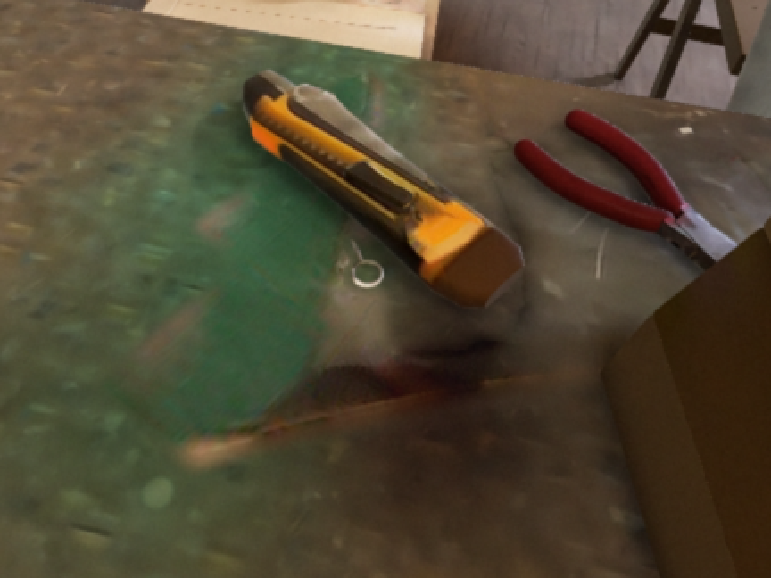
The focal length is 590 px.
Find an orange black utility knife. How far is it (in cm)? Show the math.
Pixel: (368, 175)
Edges: (351, 217), (401, 155)
Size in the image = √((401 - 351)² + (217 - 155)²) = 80 px
Real size ≈ 3.4 cm
Depth = focal length × real size / size in the image = 590 × 3.4 / 80 = 25.1 cm
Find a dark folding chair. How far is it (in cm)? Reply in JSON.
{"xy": [737, 15], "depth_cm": 89.2}
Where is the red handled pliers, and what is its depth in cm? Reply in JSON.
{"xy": [700, 236], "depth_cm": 24.4}
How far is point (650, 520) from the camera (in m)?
0.187
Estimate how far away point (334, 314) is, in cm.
23.0
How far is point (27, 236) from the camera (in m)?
0.246
